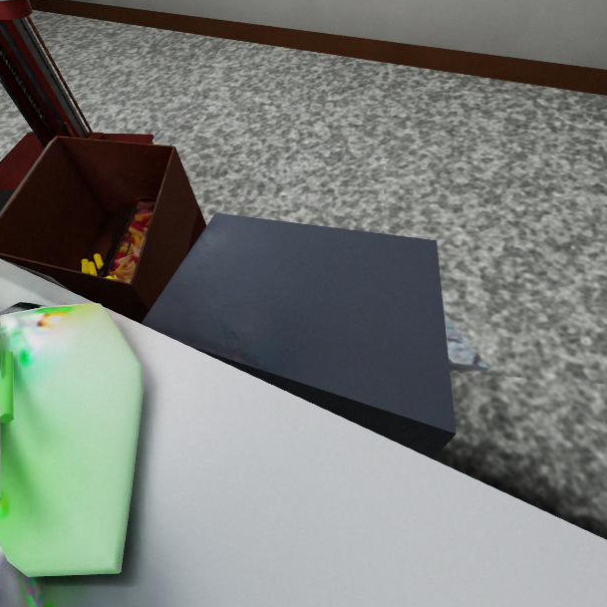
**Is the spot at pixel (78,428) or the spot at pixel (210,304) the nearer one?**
the spot at pixel (78,428)

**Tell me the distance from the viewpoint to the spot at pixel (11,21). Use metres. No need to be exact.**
~1.27 metres

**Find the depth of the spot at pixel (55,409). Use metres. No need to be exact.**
~0.41 metres

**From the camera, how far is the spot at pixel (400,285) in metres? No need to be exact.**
~0.71 metres

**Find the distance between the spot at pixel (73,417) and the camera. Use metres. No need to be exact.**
~0.41 metres

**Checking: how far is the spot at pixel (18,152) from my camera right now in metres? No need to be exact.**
~1.68 metres

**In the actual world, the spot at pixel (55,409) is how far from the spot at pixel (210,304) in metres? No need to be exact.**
~0.34 metres

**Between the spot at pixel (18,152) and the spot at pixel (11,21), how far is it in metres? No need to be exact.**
~0.54 metres

